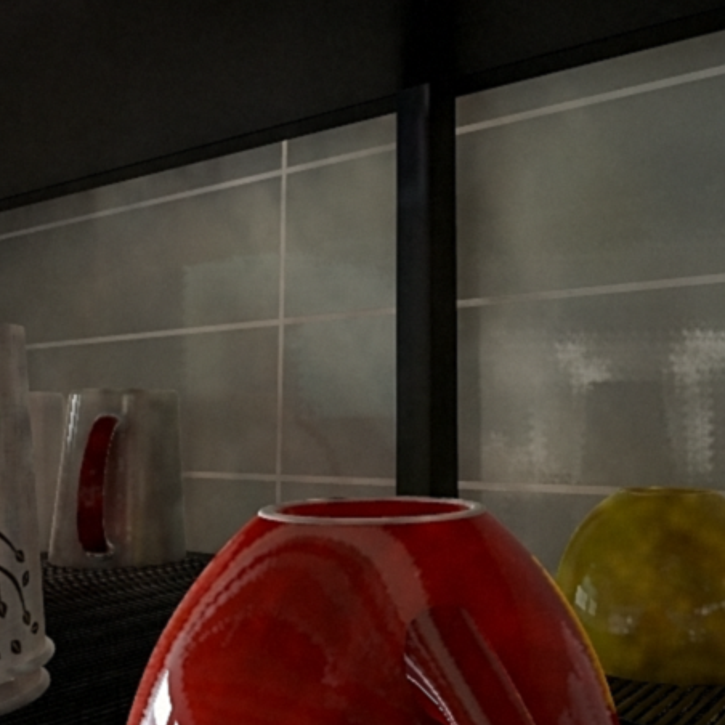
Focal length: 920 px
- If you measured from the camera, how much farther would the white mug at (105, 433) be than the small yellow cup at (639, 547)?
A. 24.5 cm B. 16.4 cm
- A
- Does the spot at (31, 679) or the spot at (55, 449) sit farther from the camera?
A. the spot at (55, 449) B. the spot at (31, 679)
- A
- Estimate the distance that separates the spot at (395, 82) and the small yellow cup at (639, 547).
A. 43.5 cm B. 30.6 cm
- B
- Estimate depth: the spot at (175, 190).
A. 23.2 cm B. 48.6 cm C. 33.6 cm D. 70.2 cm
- D
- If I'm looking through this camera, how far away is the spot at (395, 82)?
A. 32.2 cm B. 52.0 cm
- B
